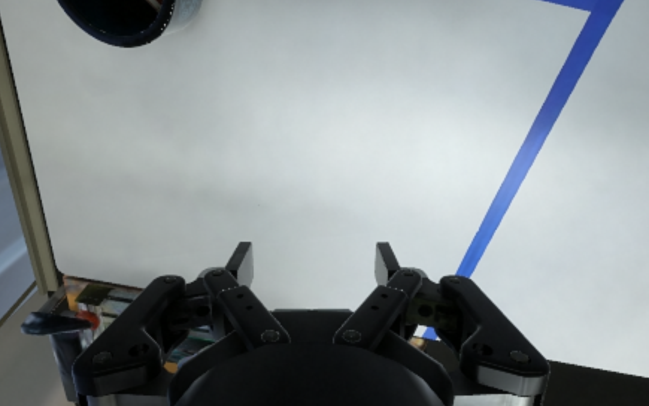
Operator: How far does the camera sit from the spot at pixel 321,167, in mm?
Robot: roughly 469 millimeters
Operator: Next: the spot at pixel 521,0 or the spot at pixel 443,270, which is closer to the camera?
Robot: the spot at pixel 521,0
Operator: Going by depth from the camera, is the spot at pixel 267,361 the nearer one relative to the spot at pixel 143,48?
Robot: yep
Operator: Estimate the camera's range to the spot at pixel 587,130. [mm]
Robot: roughly 433 millimeters
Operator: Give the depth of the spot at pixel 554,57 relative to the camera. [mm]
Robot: roughly 395 millimeters
